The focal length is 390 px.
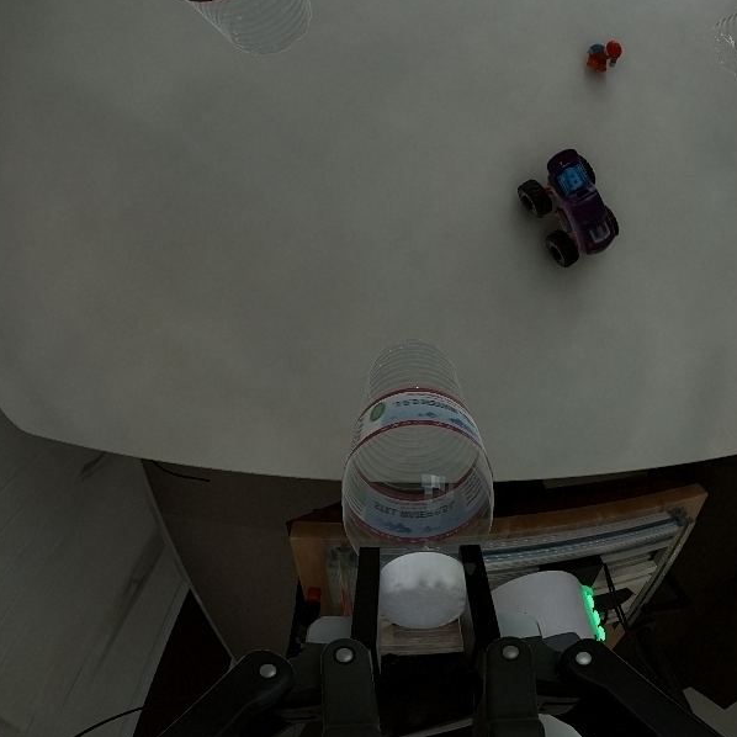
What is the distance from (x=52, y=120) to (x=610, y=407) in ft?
1.907

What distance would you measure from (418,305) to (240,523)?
4.605 ft

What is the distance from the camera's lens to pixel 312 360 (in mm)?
302

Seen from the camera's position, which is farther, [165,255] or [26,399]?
[26,399]

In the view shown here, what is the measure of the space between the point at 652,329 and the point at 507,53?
0.256m

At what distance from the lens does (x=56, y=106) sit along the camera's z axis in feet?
0.720

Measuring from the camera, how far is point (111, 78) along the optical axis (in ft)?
0.700

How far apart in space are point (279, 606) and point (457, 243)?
1.926m

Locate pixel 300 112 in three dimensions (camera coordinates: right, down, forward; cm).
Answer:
(-5.1, -17.6, 22.9)

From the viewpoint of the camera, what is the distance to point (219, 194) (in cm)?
25.4

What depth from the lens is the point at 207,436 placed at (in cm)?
33.8

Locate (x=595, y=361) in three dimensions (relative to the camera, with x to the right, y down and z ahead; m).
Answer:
(0.190, -0.004, 0.291)

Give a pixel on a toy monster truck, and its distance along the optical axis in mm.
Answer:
[566, 179], 198 mm

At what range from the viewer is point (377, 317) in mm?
286

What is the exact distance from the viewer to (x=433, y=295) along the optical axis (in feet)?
0.910

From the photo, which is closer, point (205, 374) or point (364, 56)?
point (364, 56)

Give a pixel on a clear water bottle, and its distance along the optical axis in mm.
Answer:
(414, 478), 125 mm

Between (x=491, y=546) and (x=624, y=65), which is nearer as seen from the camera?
(x=624, y=65)

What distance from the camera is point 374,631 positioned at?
0.088m
